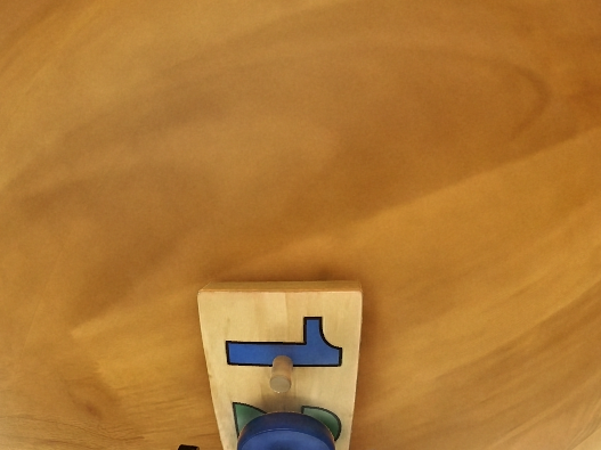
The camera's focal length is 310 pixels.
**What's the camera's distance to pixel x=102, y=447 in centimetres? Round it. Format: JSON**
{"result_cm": 12}

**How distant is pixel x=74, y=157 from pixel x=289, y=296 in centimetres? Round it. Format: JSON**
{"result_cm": 10}

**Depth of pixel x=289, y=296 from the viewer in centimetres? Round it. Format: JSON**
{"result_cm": 10}

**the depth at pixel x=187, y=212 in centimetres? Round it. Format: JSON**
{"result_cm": 10}

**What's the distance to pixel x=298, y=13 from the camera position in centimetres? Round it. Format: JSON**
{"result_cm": 9}

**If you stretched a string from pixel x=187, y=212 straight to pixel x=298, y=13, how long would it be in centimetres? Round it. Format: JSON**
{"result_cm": 8}

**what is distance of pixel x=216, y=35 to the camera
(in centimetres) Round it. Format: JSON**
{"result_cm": 9}

